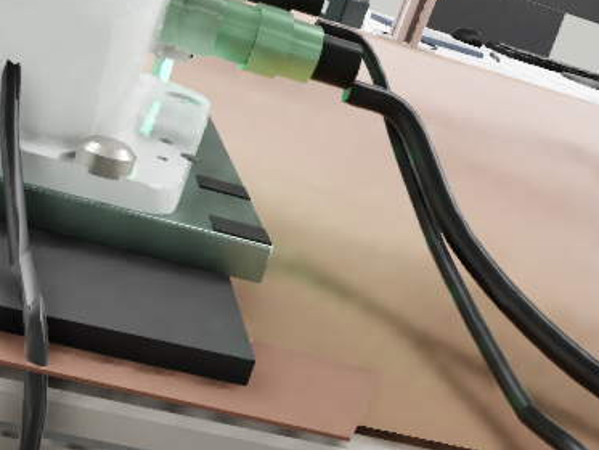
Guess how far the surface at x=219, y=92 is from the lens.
56.7 cm.
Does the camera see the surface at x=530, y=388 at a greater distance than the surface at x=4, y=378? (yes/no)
Yes.
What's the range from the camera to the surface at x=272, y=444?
21.2 cm.
